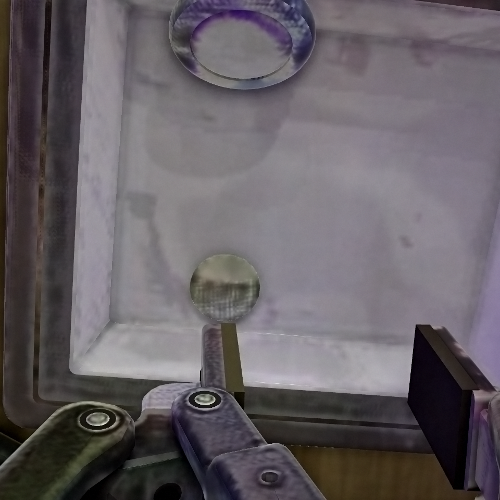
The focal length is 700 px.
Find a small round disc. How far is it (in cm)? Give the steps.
Pixel: (236, 289)
Edges: (190, 293), (259, 281)
Apparent size = √((259 − 190)² + (293 − 281)²) = 70 px
Real size ≈ 2.1 cm
Distance = focal length × real size ÷ apparent size = 700 × 2.1 ÷ 70 = 21.0 cm
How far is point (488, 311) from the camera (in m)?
0.212
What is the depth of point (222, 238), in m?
0.207
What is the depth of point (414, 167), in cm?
20.5
